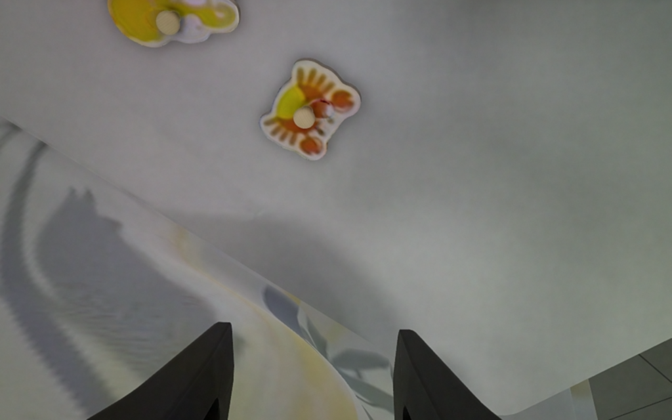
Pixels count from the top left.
Input: Which is closer to the camera if you compare point x=289, y=106 and point x=513, y=256?
Output: point x=289, y=106
Input: Determine whether point x=531, y=45 or point x=646, y=275 is closer to the camera.
Output: point x=531, y=45
Input: What depth does the camera see point x=302, y=218 at?
Output: 37.0 centimetres
